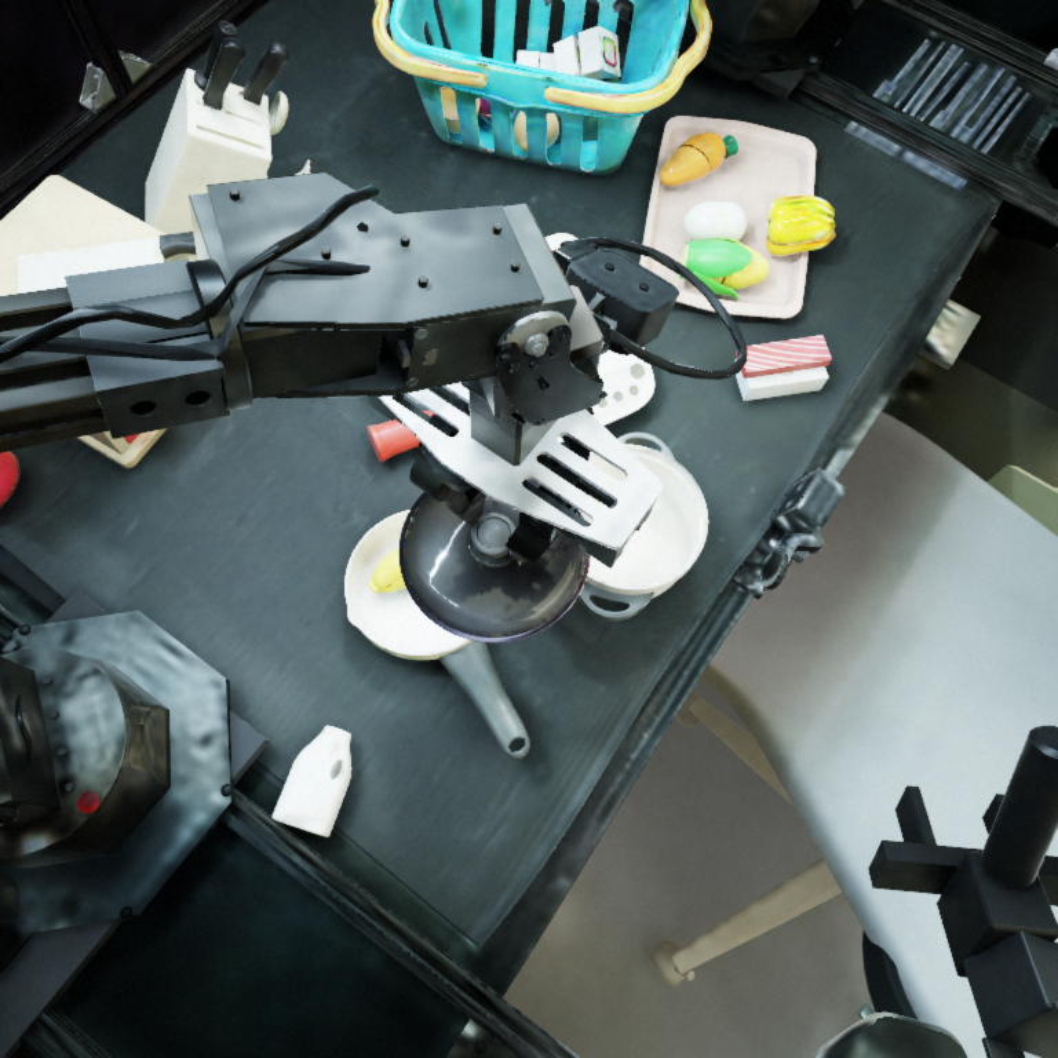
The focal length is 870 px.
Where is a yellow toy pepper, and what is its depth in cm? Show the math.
Location: (784, 216)
Edge pixels: (770, 219), (833, 219)
Size in the image = 833 - 770 = 63 px
Actual size: about 5.5 cm
Distance = focal length * actual size / size in the image = 870 * 5.5 / 63 = 76.0 cm
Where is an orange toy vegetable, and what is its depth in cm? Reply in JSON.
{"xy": [726, 145], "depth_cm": 82.4}
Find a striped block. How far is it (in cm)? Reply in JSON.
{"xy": [758, 356], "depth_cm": 73.2}
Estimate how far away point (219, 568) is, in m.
0.68
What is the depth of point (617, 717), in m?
0.65
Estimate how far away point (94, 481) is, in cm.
70.3
